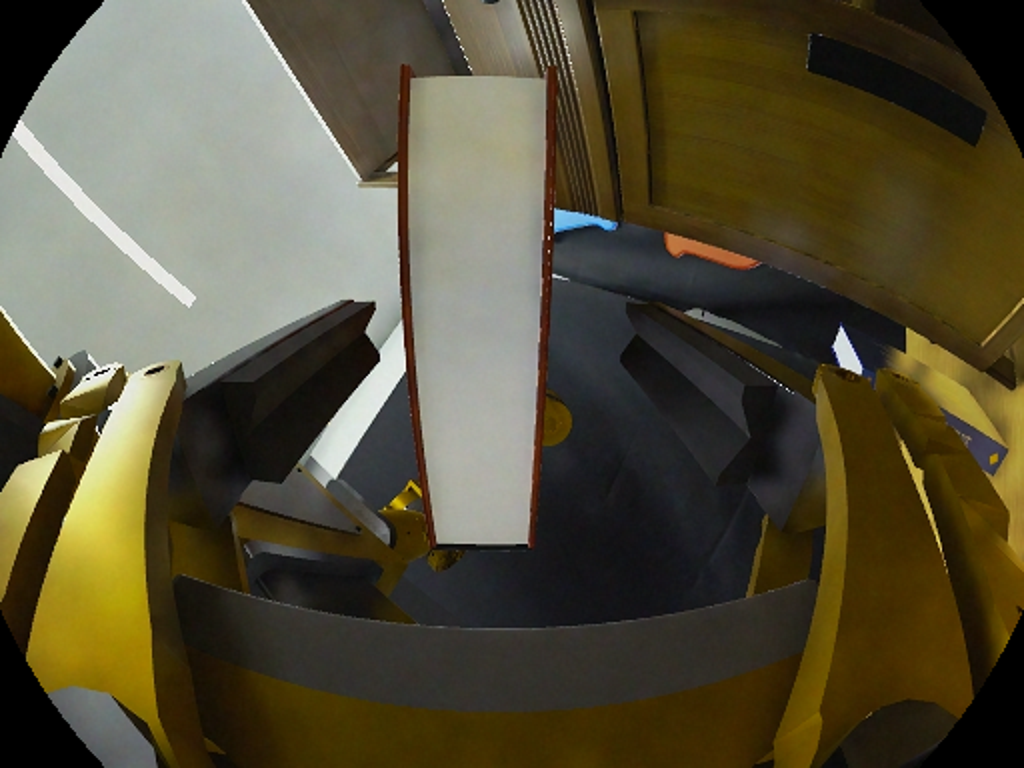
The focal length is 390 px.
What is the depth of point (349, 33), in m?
0.435
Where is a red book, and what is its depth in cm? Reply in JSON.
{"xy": [465, 273], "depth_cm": 9.8}
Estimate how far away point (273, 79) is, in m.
1.027
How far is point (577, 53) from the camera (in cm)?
24.0
